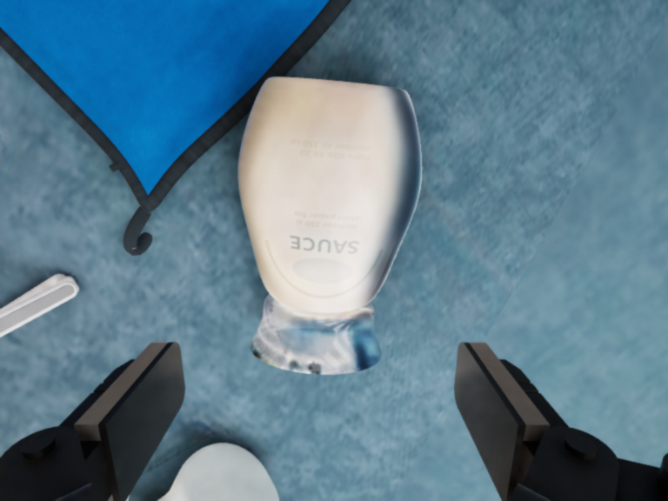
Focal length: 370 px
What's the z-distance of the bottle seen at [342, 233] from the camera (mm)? 177 millimetres or so.
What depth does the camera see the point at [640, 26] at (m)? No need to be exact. It's roughly 0.19 metres from the lens.
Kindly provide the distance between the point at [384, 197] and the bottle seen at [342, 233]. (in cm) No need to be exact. Around 3 centimetres, point to point.
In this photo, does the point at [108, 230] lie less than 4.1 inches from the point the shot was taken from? no
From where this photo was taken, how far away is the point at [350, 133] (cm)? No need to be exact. 16 centimetres, roughly.
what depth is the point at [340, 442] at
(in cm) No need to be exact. About 28 centimetres from the camera.
